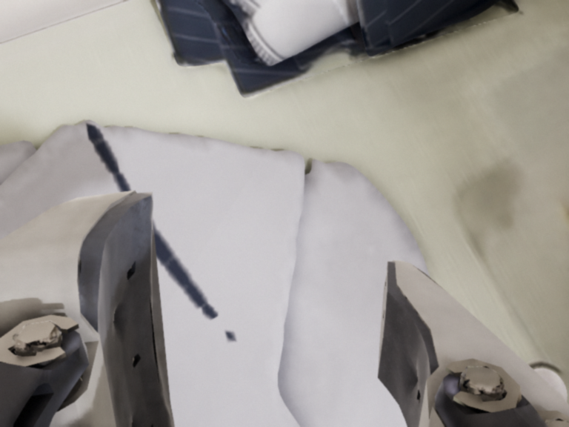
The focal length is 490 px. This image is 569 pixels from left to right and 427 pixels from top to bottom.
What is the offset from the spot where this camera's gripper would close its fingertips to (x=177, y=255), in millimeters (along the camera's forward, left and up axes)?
(124, 50, -6)

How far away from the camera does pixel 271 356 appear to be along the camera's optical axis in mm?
223

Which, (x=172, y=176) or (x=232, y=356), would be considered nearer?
(x=232, y=356)

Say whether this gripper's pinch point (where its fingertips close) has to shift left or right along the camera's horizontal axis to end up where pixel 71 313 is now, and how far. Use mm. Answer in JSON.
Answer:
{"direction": "left", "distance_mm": 26}

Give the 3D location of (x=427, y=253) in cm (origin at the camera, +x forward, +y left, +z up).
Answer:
(25.0, -7.3, -2.1)

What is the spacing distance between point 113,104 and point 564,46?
0.26m

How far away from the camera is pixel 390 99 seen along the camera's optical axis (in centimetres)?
27.3

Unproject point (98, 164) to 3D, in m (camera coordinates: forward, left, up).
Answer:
(0.252, 0.096, 0.025)

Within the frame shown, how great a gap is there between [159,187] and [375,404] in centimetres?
14.8

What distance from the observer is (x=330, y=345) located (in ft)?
0.76

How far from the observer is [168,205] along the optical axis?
24.4 cm

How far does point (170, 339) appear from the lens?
0.22m

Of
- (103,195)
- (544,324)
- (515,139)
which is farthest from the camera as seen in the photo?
(515,139)

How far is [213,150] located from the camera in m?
0.26

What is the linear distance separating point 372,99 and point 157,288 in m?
0.21

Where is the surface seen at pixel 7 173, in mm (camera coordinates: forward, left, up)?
(251, 142, 20)

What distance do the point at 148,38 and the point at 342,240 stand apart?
15.9 cm

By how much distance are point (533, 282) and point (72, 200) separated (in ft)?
0.78

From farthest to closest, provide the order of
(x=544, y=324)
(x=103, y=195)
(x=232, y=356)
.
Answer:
(x=544, y=324)
(x=232, y=356)
(x=103, y=195)

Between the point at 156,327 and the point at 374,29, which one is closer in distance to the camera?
the point at 156,327

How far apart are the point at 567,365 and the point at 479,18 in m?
0.20

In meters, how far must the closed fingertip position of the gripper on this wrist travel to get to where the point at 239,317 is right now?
0.12

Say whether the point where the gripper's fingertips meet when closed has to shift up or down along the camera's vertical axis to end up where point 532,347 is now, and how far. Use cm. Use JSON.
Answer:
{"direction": "down", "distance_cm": 5.1}

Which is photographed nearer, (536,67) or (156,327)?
(156,327)

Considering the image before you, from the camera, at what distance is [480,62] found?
28.1 centimetres

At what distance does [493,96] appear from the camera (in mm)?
275

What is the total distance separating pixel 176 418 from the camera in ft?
0.70
